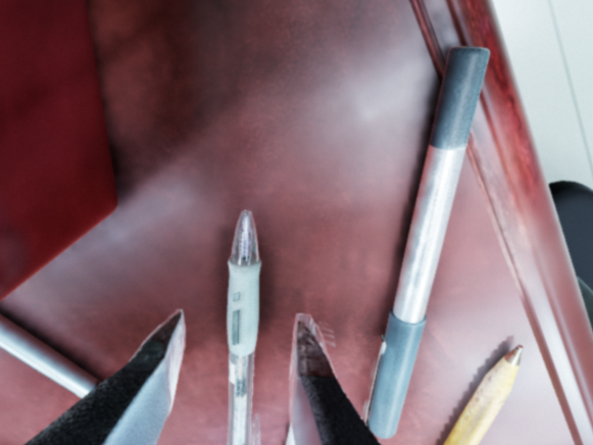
<question>Please tell me the depth of the yellow pencil @ (x=496, y=394) as seen from the camera. [centimeters]</question>
<answer>about 13.4 cm</answer>
<question>Estimate the camera's range to the clear pen @ (x=240, y=313). [centimeters]</question>
<answer>about 12.9 cm</answer>
<question>what is distance of the spot at (x=120, y=119) to the camera
[centimeters]</question>
<answer>about 11.5 cm</answer>
<question>Is the spot at (x=283, y=69) farther from the camera than the spot at (x=502, y=290), or is it the other way around?</question>
<answer>the spot at (x=502, y=290)</answer>
<question>Is it the spot at (x=186, y=58) or the spot at (x=587, y=133) that's closer to the camera?</question>
<answer>the spot at (x=186, y=58)</answer>
<question>Give me the direct distance from the clear pen @ (x=240, y=313) to the spot at (x=160, y=184). [centimeters]</question>
<answer>about 5.0 cm</answer>
<question>So how far away from us is the spot at (x=160, y=184) in this picture, in centimeters?</question>
<answer>about 12.3 cm</answer>
<question>Guess how far the spot at (x=393, y=357) is from the lens. [centimeters]</question>
<answer>about 13.0 cm</answer>
